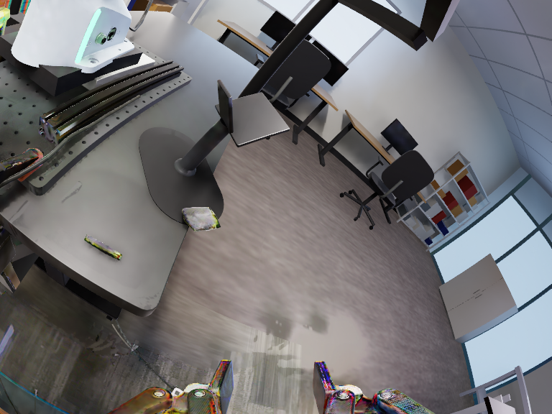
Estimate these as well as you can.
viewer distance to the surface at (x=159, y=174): 0.296 metres
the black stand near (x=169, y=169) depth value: 0.312 metres
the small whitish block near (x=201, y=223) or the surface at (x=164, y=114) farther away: the surface at (x=164, y=114)
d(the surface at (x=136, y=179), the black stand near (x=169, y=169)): 0.051 metres
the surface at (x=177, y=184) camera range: 0.307 metres
